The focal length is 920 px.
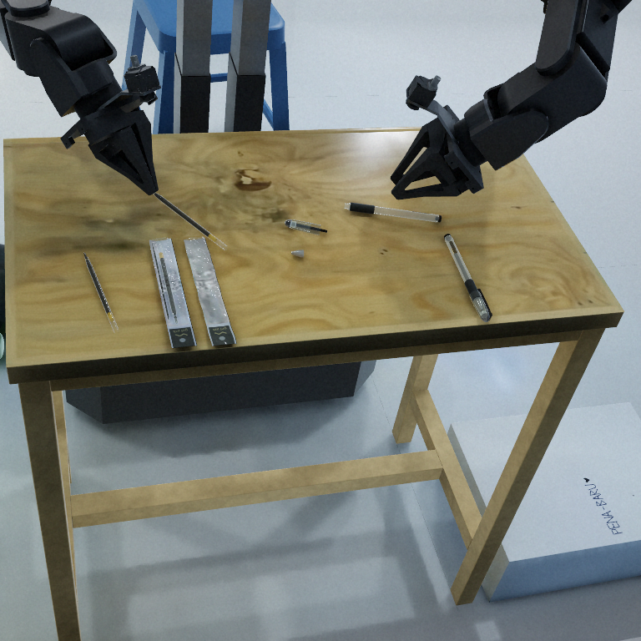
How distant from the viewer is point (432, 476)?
5.164 feet

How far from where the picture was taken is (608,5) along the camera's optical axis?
1.05 meters

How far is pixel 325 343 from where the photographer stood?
3.241 ft

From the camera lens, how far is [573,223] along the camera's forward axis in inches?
93.65

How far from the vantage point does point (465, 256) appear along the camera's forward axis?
111.1cm

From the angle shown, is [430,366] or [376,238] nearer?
[376,238]

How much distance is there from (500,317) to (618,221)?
59.30 inches

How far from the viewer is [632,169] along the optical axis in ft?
8.51

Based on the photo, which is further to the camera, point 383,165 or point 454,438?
point 454,438

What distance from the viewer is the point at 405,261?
1.09 m

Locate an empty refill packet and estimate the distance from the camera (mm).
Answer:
(209, 300), 995 mm

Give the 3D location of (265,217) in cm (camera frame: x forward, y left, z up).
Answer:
(111.6, 6.6, 12.5)

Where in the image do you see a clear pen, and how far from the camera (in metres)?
(381, 210), 1.140 metres

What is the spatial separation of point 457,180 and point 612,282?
1282mm

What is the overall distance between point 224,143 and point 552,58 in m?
0.44

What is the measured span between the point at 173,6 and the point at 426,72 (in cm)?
107.2

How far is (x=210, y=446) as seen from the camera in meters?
1.73

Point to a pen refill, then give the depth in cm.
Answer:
[102,295], 97.9 cm

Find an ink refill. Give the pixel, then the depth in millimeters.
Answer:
(189,220), 1017 millimeters

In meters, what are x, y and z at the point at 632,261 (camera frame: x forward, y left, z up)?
(2.295, -0.776, 0.146)

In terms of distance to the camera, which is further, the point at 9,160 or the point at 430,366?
the point at 430,366
